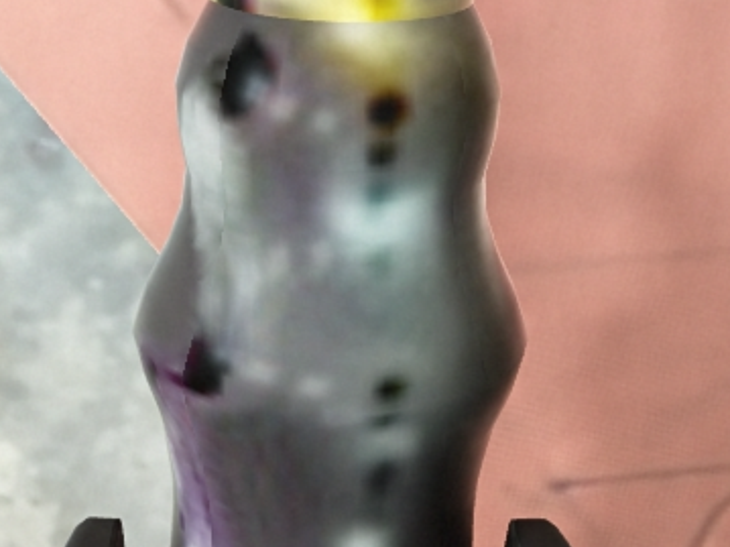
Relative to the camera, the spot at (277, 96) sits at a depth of 8.0 cm.
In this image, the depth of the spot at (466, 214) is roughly 8.7 cm.
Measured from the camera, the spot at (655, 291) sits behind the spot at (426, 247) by 8.8 cm.
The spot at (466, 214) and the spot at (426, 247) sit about 0.4 cm from each other.
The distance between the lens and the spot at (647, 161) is 16.5 cm.
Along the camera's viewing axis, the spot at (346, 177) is 8.1 cm out.
